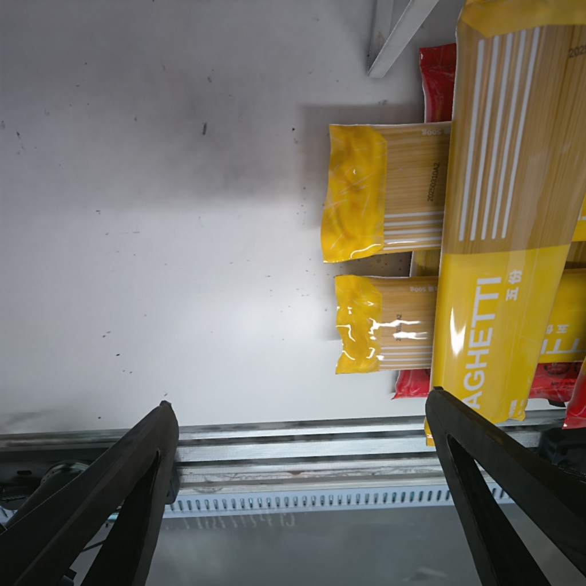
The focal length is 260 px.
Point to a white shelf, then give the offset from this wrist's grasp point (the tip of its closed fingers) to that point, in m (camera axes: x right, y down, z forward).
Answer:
[380,61], offset (0.054, -0.191, 0.072)

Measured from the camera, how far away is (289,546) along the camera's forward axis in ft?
1.197

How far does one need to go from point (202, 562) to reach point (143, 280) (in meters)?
0.416

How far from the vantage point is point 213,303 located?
247 millimetres

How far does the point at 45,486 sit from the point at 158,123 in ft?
1.150

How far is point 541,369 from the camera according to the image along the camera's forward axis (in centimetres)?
24.3

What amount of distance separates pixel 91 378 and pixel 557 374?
1.479 ft

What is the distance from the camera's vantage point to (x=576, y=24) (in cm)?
12.4

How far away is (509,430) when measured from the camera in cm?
30.3

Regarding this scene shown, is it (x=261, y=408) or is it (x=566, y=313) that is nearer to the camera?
(x=566, y=313)

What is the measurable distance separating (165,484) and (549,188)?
231 millimetres

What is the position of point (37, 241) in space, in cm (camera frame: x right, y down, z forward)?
(-22.0, -4.5, 22.8)

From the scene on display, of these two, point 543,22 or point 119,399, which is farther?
point 119,399

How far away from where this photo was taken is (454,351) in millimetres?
180

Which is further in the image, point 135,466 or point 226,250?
point 226,250

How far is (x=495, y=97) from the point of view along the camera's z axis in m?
0.133

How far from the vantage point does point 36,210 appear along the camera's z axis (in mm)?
220

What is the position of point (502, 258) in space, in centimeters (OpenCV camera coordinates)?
(12.6, -2.0, 15.9)
